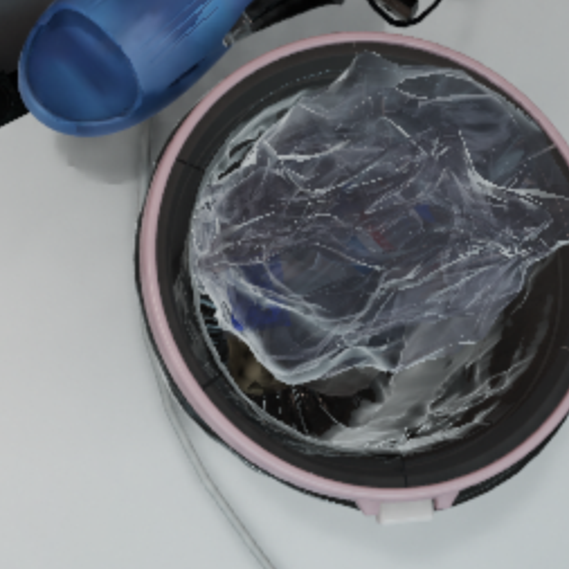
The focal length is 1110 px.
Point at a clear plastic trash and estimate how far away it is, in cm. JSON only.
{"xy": [408, 176], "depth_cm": 54.2}
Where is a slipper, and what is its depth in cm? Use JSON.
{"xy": [113, 34], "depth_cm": 69.5}
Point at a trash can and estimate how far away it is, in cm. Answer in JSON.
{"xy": [385, 500], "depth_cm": 55.3}
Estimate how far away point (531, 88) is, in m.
0.900
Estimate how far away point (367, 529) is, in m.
0.811
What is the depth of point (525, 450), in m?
0.565
